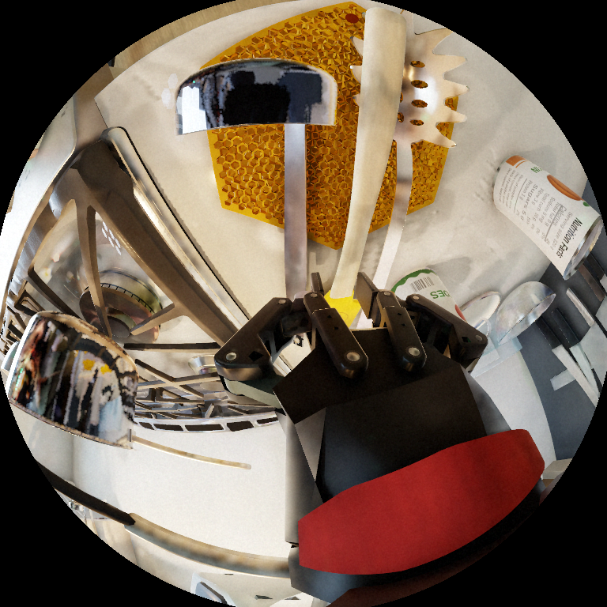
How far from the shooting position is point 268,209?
0.137 meters

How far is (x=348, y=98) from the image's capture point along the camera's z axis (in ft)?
0.276

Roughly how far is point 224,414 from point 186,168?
0.517 metres

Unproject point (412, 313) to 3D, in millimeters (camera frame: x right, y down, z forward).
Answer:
(67, 6, 121)

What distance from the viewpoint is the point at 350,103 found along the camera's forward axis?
0.087 m

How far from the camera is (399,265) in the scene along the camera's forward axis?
210mm

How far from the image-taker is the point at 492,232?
183 millimetres

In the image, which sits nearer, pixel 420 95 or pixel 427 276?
pixel 420 95

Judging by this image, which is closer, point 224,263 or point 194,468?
point 224,263

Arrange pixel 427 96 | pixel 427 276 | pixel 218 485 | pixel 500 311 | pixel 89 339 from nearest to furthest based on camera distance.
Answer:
pixel 427 96 → pixel 89 339 → pixel 427 276 → pixel 500 311 → pixel 218 485

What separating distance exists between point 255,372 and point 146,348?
0.179 meters

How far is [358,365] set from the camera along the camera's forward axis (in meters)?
0.071

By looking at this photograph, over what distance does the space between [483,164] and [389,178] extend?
10.8 cm

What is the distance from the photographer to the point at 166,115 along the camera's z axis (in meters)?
0.074

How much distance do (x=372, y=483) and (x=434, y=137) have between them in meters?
0.149

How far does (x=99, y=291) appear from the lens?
0.383 feet

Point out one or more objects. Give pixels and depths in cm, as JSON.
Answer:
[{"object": "yellow spatula", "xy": [375, 98], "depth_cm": 5.9}, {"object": "steel ladle", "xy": [219, 102], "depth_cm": 3.9}, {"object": "pasta server", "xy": [429, 133], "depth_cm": 8.1}, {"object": "steel saucepan", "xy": [88, 399], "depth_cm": 9.6}, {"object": "bowl", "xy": [541, 296], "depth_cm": 23.1}, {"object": "white can", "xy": [513, 182], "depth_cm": 10.6}]

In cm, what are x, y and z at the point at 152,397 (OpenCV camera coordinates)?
(-30.7, 19.1, 33.2)
